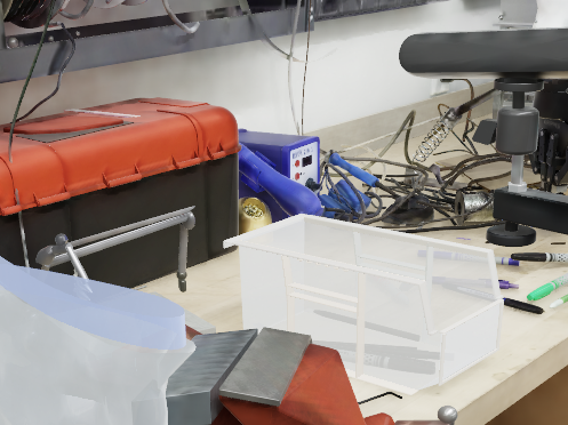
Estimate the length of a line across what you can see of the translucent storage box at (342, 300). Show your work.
Real size ≈ 29.1 cm
Opposite edges: (241, 281), (500, 331)
Apparent size = √((500 − 241)² + (331 − 281)²) = 264 px
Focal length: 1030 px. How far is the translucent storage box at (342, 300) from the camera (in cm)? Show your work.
Distance from the camera = focal length × real size ÷ apparent size = 1030 × 29.1 ÷ 264 = 113.5 cm
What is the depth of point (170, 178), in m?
1.407
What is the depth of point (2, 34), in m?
1.265
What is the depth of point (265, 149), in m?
1.595
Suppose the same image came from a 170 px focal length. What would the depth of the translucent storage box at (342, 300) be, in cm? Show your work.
Distance from the camera = focal length × real size ÷ apparent size = 170 × 29.1 ÷ 264 = 18.7 cm
